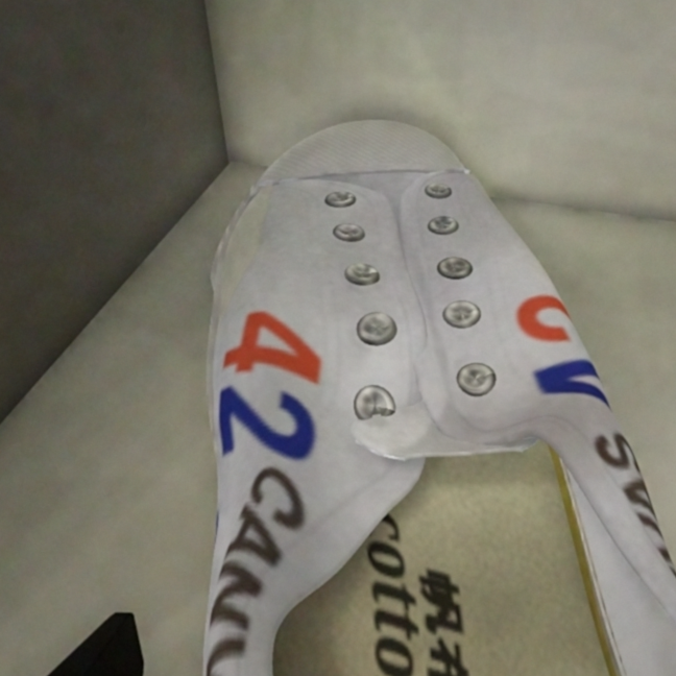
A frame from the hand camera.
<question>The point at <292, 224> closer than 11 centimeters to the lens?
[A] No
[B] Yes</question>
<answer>A</answer>
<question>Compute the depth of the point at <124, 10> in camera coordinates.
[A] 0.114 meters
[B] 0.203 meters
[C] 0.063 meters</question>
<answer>B</answer>
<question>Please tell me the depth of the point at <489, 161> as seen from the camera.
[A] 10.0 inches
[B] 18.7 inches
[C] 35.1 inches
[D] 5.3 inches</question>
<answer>A</answer>
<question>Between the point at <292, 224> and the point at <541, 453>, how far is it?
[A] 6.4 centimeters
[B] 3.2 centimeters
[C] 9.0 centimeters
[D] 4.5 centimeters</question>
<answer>C</answer>
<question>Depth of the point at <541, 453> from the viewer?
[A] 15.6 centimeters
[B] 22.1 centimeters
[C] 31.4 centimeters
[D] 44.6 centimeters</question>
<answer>A</answer>
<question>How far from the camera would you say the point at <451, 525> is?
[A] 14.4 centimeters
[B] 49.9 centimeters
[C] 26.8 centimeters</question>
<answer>A</answer>
